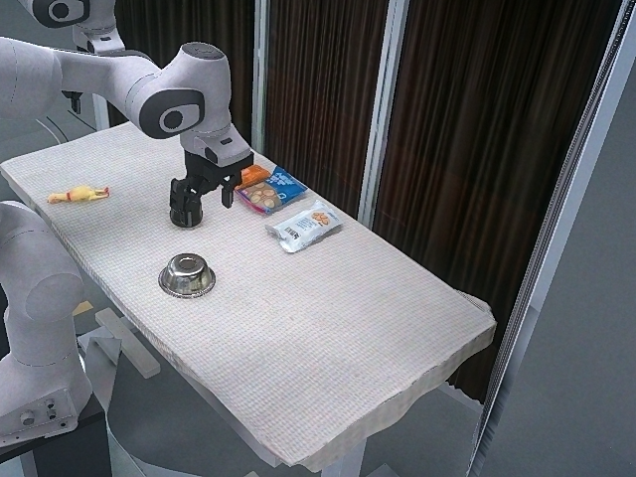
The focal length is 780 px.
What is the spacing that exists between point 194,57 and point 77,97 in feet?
1.91

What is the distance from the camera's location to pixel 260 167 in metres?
2.14

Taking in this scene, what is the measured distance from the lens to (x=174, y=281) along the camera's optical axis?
1.73 metres

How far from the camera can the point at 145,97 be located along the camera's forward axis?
3.941 ft

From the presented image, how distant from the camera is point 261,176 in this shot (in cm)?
210.3

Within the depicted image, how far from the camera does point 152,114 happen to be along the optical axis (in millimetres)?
1204

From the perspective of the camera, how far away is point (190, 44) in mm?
1253

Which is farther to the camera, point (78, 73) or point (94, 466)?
point (94, 466)

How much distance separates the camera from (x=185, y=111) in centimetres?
122.7

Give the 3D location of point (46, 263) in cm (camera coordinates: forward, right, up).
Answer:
(117.7, -41.0, -3.8)

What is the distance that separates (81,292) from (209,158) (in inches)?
11.87

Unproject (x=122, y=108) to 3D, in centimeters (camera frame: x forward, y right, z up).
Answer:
(125.1, -31.3, 20.8)

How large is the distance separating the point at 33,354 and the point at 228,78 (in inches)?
22.32

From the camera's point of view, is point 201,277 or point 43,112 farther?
point 201,277

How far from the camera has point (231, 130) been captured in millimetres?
1329

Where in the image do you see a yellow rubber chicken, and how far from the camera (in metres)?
[89,195], 1.961 metres

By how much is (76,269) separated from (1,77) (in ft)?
1.07

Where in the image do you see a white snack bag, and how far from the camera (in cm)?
(294,228), 193.2 cm

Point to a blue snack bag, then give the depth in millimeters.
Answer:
(278,194), 2023 millimeters
